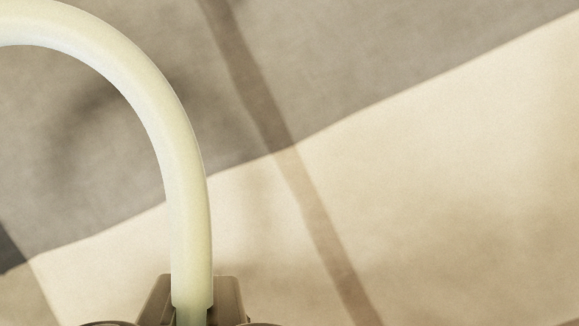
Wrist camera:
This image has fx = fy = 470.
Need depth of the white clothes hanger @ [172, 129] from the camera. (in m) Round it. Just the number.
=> 0.07
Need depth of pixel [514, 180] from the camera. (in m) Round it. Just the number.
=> 0.12
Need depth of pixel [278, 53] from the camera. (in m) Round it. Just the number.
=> 0.11
